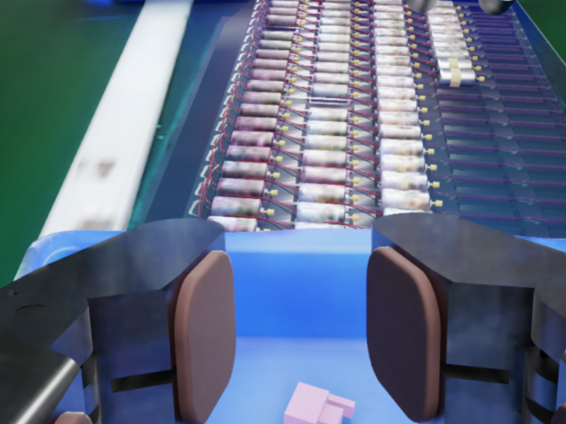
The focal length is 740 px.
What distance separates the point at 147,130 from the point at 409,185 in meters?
0.18

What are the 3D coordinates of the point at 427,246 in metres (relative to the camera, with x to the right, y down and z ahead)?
(0.028, 0.007, 0.145)

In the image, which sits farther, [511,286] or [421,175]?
[421,175]

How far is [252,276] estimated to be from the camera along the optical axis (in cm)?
30.2

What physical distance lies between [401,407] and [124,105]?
395 mm

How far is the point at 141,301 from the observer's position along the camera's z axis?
0.408 ft

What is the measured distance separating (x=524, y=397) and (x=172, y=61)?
18.82 inches

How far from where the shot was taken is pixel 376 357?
15.6 centimetres

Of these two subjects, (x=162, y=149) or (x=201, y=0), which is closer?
(x=162, y=149)

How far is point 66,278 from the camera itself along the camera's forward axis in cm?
13.1

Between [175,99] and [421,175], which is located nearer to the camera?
[421,175]

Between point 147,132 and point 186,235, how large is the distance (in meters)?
0.33

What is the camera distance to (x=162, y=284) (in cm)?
12.7

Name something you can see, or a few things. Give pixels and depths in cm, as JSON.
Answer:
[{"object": "white rail", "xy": [106, 153], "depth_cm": 44.7}, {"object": "motor", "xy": [409, 148], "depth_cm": 40.1}]

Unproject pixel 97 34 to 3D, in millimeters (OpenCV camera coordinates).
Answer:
(-154, -149, 612)

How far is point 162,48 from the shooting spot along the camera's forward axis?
581 millimetres

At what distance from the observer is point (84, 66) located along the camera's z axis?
22.01 inches

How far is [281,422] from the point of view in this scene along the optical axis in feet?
0.93
